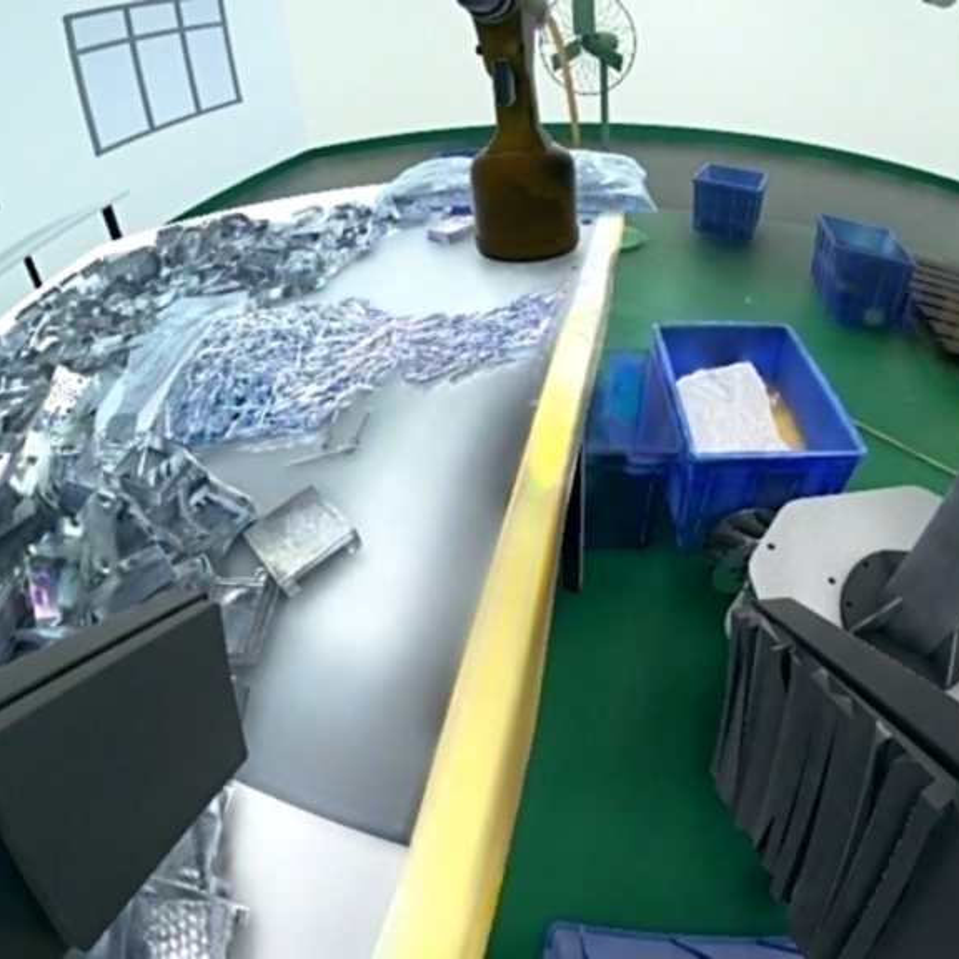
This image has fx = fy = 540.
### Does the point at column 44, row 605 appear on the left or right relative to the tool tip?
Left.

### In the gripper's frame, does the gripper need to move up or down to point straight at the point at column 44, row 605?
Down.

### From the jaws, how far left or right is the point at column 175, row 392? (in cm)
23.3 cm to the left.

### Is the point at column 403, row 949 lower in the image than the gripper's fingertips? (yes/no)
Yes.

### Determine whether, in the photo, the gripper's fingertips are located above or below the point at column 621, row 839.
Above.

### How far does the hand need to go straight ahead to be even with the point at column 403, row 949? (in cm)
3.9 cm.

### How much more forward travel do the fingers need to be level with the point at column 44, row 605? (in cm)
8.9 cm.

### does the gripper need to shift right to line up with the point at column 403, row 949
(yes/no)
No.

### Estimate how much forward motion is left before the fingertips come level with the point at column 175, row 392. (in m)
0.248 m.

